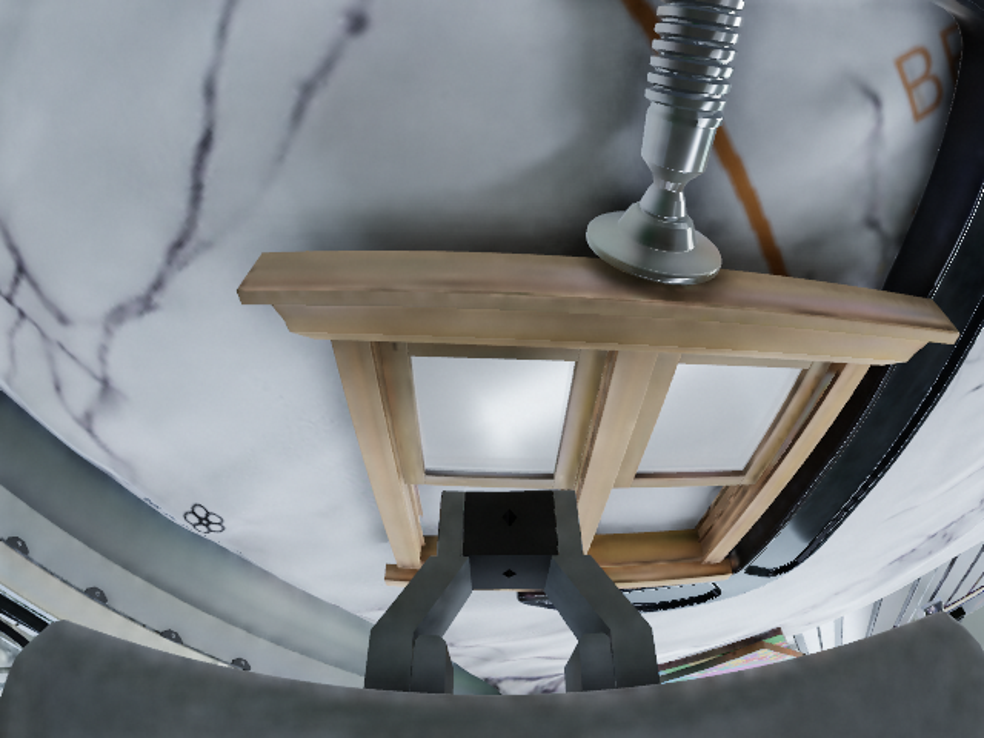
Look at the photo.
Query: Quick sanity check: is point <518, 123> closer than 53 mm to the end effector tips?
Result: no
Query: Determine the axial distance between the fingertips and the puzzle board at <686, 661>. [millimeters] Number only.
Result: 31
Query: Is the wooden window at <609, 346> positioned to the left or right of the gripper in this frame?
Result: right
Query: Distance-wise, which is closer to the fingertips: point <924, 14> or point <728, 85>?
Result: point <728, 85>
Query: I'd like the distance from the camera to the wooden window. [millimeters] Number only.
Result: 103
